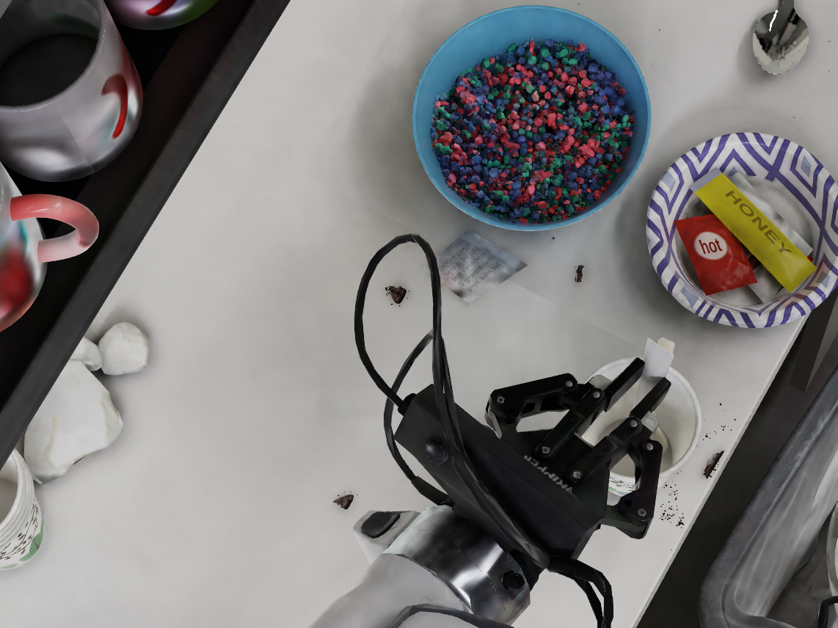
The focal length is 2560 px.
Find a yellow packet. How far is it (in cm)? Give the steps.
Location: (767, 250)
Edge pixels: (700, 177), (803, 280)
Size in the image = sqrt((803 - 700)^2 + (280 - 177)^2) = 146 px
True size ≈ 10.7 cm
Distance = focal length * true size / size in the image = 2560 * 10.7 / 146 = 187.6 cm
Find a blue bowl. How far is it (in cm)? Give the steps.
Location: (607, 53)
Edge pixels: (411, 118), (651, 118)
Size in the image = 651 - 411 = 240 px
True size ≈ 17.6 cm
Distance = focal length * true size / size in the image = 2560 * 17.6 / 240 = 187.7 cm
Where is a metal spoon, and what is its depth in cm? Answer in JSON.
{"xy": [784, 44], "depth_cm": 193.8}
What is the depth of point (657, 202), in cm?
187.5
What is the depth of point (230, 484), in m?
1.880
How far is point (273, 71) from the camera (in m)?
1.968
